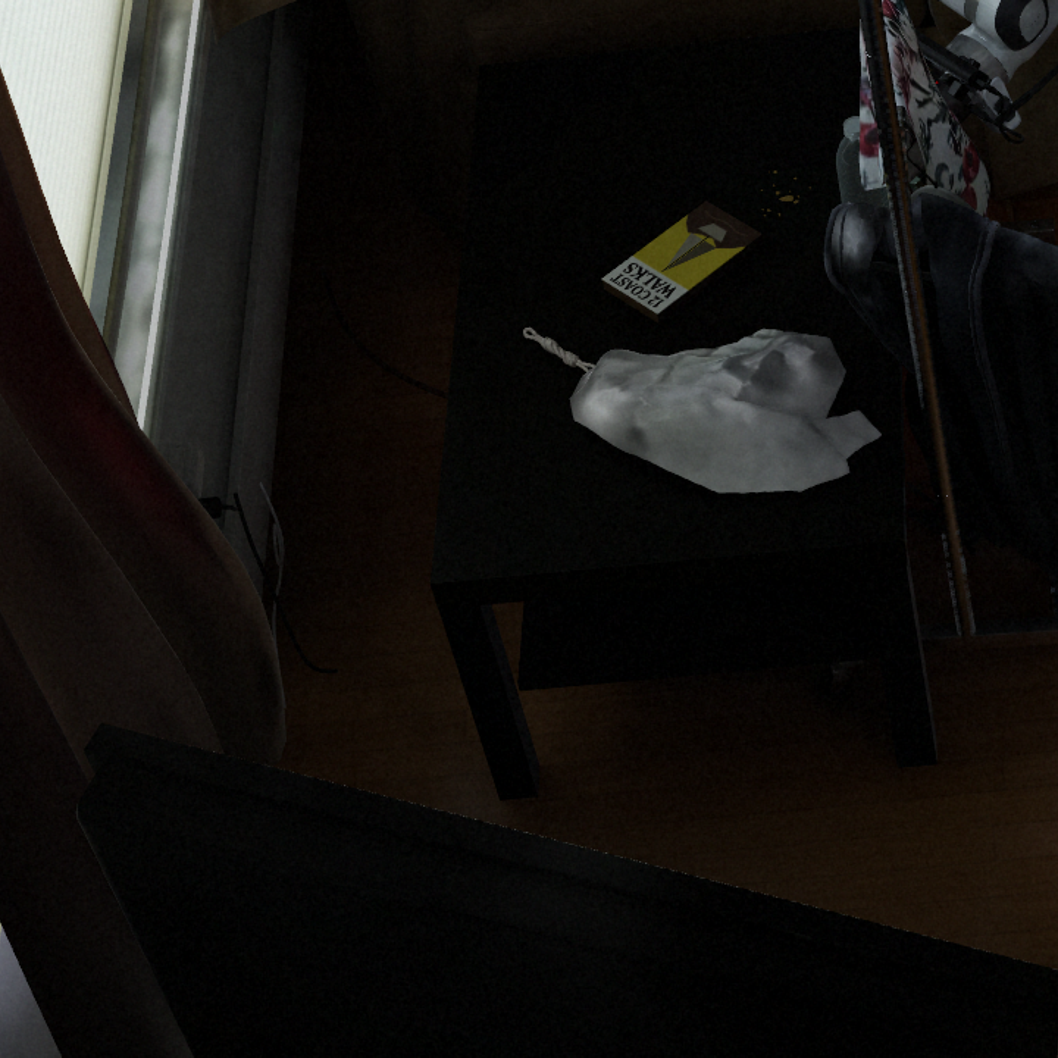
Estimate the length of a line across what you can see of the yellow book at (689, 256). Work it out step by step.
Real span ≈ 18.7 cm
Edges: (627, 304), (738, 220)
Span in the image = √((738 - 627)² + (304 - 220)²) = 139 px
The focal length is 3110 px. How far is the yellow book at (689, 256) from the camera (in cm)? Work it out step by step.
Distance from the camera = focal length · real span / span in the image = 3110 · 18.7 / 139 = 418.4 cm
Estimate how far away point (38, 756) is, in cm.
266.3
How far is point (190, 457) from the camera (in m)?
3.940
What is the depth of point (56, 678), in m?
2.841
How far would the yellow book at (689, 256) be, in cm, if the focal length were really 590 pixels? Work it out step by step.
Distance from the camera = focal length · real span / span in the image = 590 · 18.7 / 139 = 79.4 cm
